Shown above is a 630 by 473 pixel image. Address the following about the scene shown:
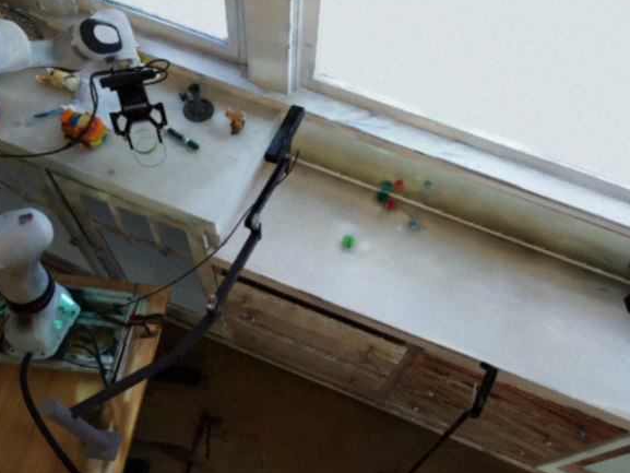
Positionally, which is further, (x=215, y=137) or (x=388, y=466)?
(x=388, y=466)

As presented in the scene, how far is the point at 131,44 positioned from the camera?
4.841 ft

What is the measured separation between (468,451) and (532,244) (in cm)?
101.7

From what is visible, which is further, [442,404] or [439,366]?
[442,404]

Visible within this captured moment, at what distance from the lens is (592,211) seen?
1530 mm

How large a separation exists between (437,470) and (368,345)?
2.736ft

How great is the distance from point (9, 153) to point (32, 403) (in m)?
0.743

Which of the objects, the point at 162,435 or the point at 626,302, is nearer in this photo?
the point at 626,302

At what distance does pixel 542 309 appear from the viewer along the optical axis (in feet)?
5.504

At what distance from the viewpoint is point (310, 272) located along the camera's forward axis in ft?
5.557

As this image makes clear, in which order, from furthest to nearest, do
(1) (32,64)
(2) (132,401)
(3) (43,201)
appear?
(3) (43,201), (2) (132,401), (1) (32,64)

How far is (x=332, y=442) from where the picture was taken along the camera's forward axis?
2260 millimetres

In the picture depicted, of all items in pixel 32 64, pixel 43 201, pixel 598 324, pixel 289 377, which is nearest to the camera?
pixel 32 64

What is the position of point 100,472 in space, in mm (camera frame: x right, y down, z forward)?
(-542, 600, 1377)

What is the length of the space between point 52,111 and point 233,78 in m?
0.539

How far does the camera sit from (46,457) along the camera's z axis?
4.555ft

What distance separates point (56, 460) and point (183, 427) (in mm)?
907

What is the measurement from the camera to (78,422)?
3.839 ft

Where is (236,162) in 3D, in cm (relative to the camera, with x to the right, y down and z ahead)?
(-22.7, -21.3, 162.6)

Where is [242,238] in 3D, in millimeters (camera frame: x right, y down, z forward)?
(-225, 10, 1740)

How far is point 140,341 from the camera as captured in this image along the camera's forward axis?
61.46 inches

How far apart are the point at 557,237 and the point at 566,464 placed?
100.2cm

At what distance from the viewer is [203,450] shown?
2216 millimetres
